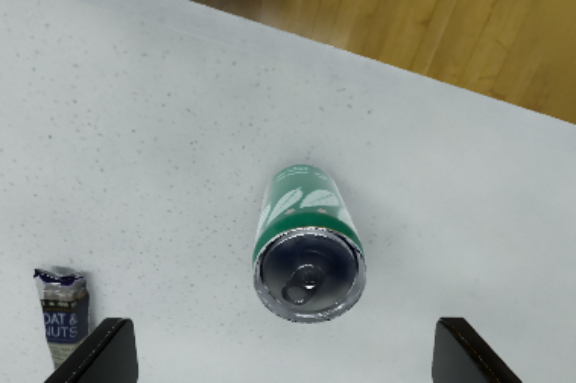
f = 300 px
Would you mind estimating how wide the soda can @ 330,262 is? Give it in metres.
0.051 m, roughly.
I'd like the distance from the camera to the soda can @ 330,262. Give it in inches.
5.6 in, roughly.
